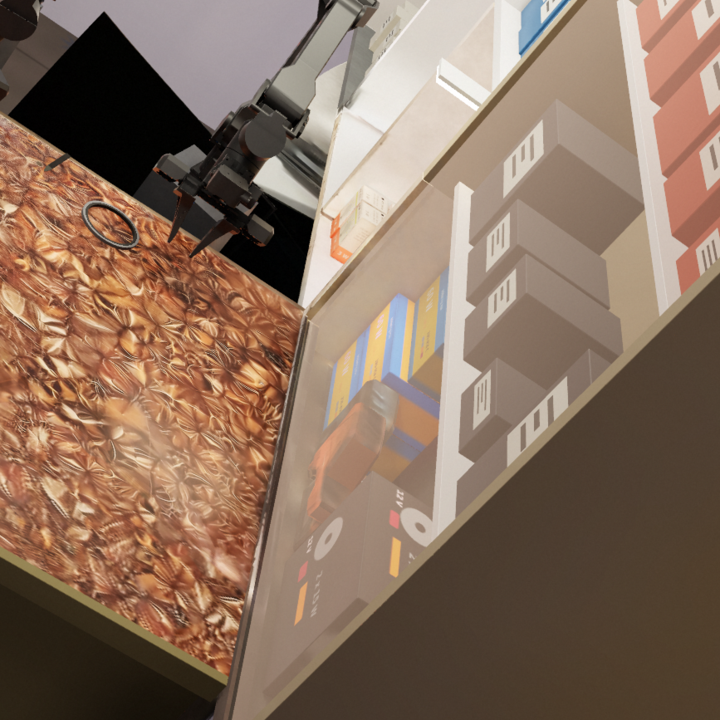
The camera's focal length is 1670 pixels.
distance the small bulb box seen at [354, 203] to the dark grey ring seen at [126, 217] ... 56 cm
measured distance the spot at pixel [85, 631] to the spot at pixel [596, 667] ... 57 cm
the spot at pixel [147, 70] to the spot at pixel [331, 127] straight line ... 52 cm
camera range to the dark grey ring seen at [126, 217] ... 240 cm
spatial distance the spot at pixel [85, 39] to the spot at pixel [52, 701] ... 156 cm
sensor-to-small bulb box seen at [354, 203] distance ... 284 cm
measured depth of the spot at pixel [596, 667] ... 164 cm
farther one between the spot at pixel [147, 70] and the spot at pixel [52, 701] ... the spot at pixel [147, 70]
